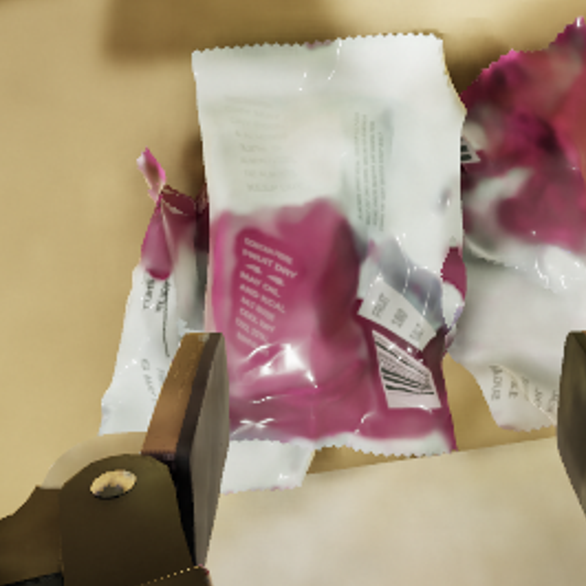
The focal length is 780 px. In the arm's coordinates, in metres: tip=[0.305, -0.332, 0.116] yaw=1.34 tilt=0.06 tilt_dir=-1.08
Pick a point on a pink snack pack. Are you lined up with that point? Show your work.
Pink snack pack: at (380, 183)
Spot straight below the gripper: (387, 259)
Gap right in the picture ≈ -0.002 m
Gap up in the picture ≈ 0.016 m
Picture right, in the arm's axes = (cos(yaw), sin(yaw)) = (cos(1.34), sin(1.34)) = (0.229, 0.973)
Picture up, in the arm's axes = (-sin(yaw), cos(yaw)) = (-0.973, 0.229)
Move = gap right · picture right + gap up · picture up = -0.002 · (0.229, 0.973) + 0.016 · (-0.973, 0.229) = (-0.016, 0.002) m
Goal = tip + move = (0.305, -0.332) + (-0.016, 0.002) = (0.289, -0.330) m
Distance to move = √((-0.016)² + 0.002²) = 0.016 m
Lined up (within 0.02 m)? 0.016 < 0.02, so yes
